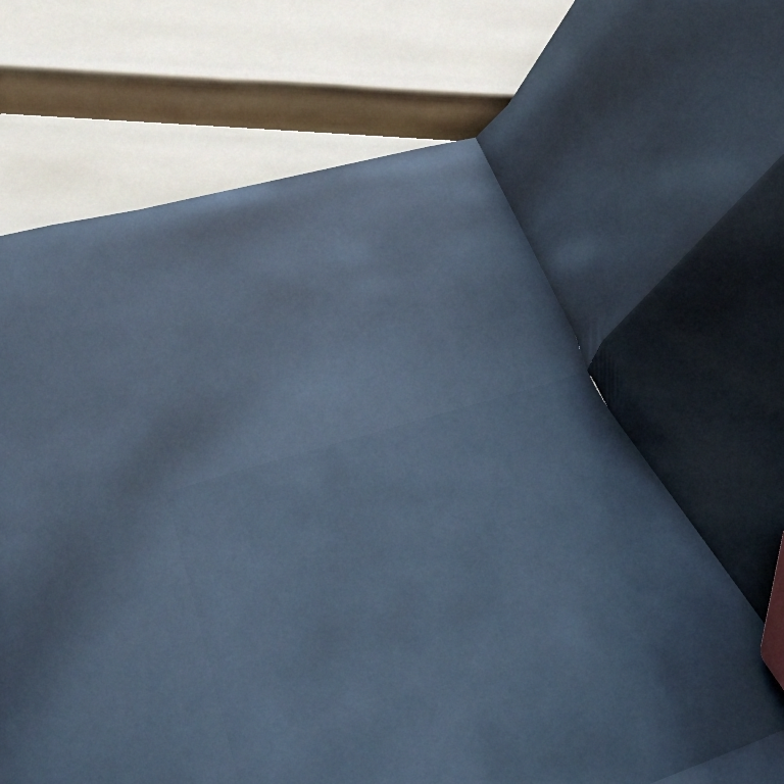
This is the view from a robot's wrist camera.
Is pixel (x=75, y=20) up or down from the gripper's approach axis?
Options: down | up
up
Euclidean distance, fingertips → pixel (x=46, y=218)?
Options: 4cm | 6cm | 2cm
6cm
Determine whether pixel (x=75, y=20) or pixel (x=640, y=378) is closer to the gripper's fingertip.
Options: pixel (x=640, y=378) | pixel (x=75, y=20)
pixel (x=640, y=378)
